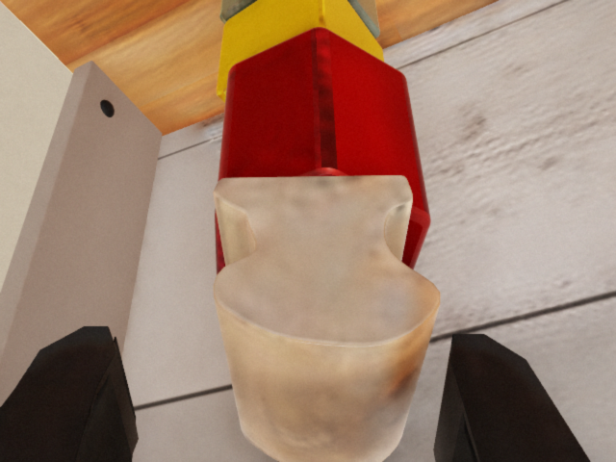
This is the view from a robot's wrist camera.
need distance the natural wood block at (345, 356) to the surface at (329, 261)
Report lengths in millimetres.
14 millimeters
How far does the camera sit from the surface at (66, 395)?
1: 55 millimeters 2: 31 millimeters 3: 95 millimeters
3
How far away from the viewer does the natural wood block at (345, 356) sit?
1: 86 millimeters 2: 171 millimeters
1
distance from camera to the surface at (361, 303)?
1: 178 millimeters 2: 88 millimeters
2
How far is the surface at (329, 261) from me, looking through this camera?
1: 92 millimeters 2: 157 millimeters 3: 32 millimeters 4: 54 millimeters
1
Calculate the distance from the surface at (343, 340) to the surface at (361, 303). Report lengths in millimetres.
6 millimeters
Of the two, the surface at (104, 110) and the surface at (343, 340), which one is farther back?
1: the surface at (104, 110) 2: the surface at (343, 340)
1
